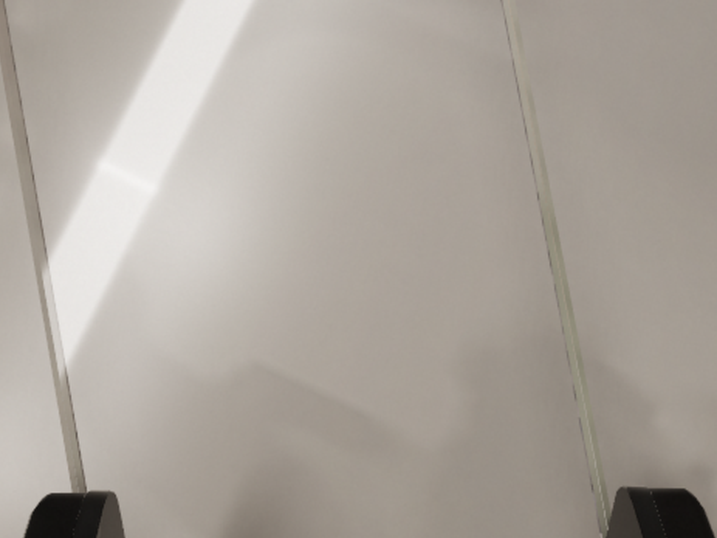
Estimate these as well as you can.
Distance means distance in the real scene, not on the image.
How far from point (677, 394) is point (682, 30)?
1.9 inches
Checking: how far is point (660, 286) from my camera right now?
5.1 inches
Give me the depth of point (652, 36).
5.2 inches
dist point (544, 64) to point (584, 317)?
1.3 inches
How far is point (544, 64) from me, looking through this camera?
5.2 inches
